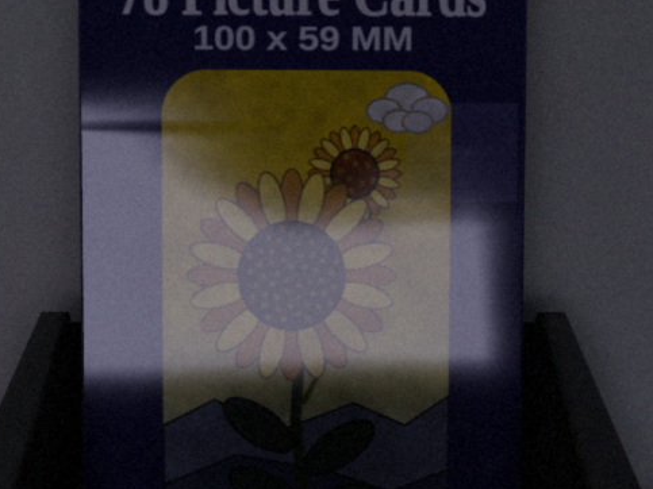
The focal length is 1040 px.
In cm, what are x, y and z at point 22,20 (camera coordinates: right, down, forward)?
(-5.0, -3.6, 17.0)

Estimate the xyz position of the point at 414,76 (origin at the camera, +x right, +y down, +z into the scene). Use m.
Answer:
(0.012, -0.022, 0.138)

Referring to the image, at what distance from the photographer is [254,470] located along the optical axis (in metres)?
0.14

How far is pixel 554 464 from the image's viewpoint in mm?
127

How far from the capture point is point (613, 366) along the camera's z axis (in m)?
0.17

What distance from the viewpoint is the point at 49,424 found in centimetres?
12.8

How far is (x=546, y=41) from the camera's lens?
6.74 inches

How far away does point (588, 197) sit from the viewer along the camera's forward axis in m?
0.17

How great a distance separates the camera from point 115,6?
5.39 inches

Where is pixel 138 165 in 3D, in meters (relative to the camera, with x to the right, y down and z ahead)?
(-0.025, -0.010, 0.137)

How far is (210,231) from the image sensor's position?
0.14 m

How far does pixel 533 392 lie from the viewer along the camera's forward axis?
13.9 cm
